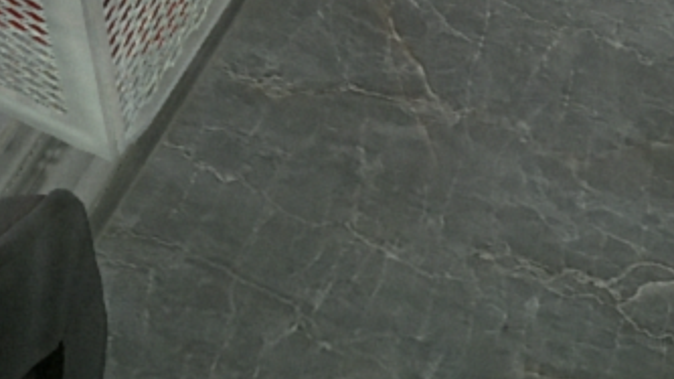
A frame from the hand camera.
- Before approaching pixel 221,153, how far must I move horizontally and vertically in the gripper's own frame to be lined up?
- Aligning the claw with pixel 221,153 in the gripper frame takes 4.0 inches left and 8.8 inches down.
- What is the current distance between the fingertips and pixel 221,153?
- Pixel 221,153 sits 17.3 inches from the gripper's fingertips.
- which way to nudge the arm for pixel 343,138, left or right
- In this image, pixel 343,138 sits on the gripper's left.
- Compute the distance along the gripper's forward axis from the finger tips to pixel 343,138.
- Ignoring sideways offset, pixel 343,138 is ahead of the fingertips along the gripper's pointing direction by 14.6 inches.
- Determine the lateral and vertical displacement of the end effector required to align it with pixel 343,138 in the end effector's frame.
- In gripper coordinates, pointing the fingers straight at pixel 343,138 calls for a shift of 2.3 inches left and 8.7 inches down.
